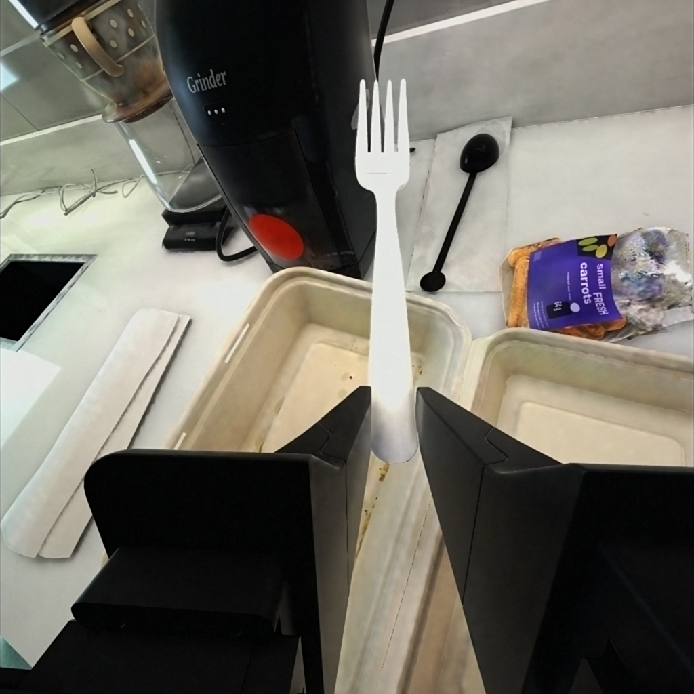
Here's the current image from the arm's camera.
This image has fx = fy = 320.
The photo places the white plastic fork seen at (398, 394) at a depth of 11.5 centimeters.
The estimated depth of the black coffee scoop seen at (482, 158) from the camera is 33.6 centimeters.
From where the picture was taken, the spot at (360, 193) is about 27.2 centimeters away.
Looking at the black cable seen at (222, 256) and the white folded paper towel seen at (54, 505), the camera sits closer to the white folded paper towel.
